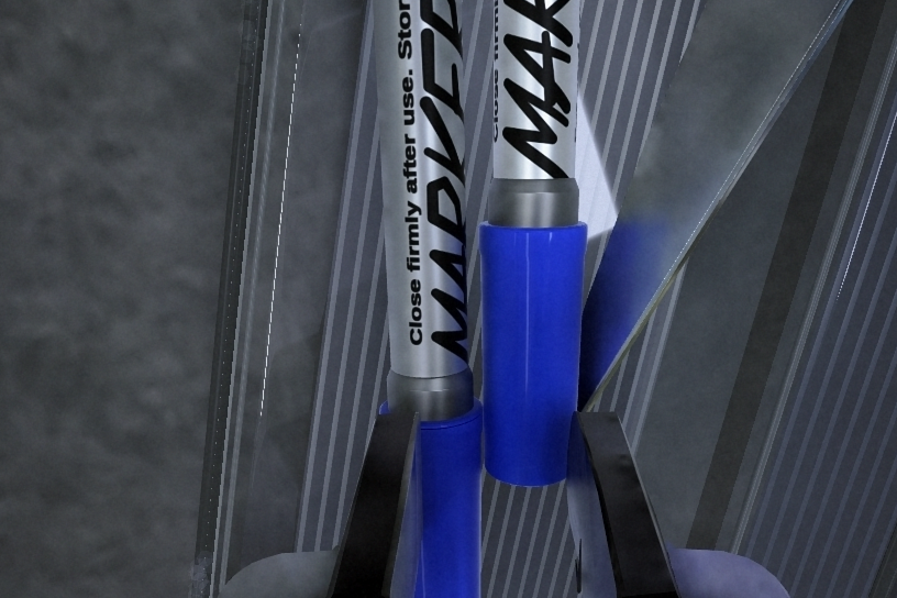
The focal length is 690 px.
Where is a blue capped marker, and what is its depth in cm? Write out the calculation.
Location: (432, 169)
Endpoints: (381, 177), (464, 175)
Apparent size = sqrt((464 - 381)^2 + (177 - 175)^2) = 83 px
Real size: about 1.2 cm
Distance from the camera = focal length * real size / apparent size = 690 * 1.2 / 83 = 10.0 cm
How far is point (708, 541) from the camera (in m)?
0.155
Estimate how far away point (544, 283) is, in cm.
10.4
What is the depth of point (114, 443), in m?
0.125
